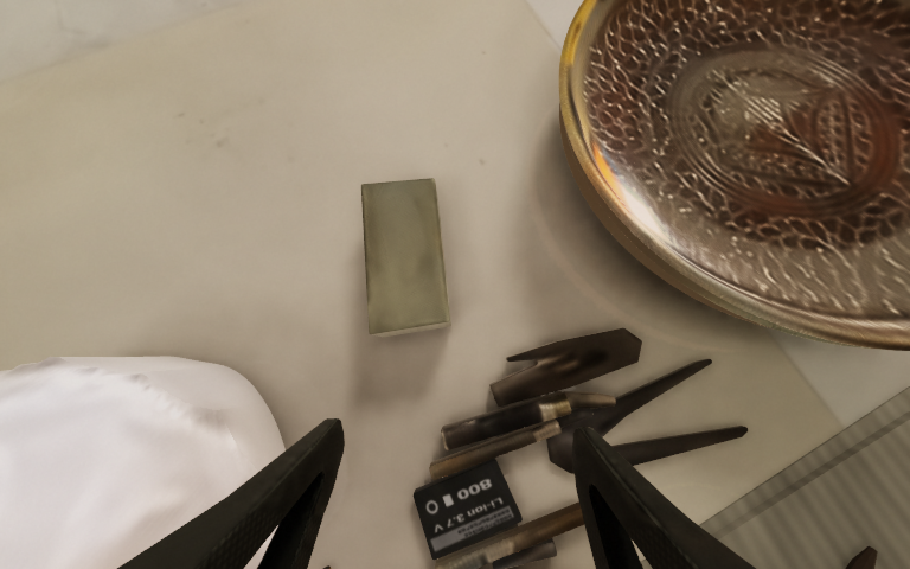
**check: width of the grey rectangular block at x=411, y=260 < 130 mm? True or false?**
True

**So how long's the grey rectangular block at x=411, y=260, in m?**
Around 0.107 m

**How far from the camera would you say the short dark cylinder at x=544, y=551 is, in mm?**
Around 156 mm

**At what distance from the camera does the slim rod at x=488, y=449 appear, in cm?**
Around 16.9 cm

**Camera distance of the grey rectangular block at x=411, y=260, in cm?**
Around 17.8 cm

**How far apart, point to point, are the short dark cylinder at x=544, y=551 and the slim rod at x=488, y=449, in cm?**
Around 6.1 cm

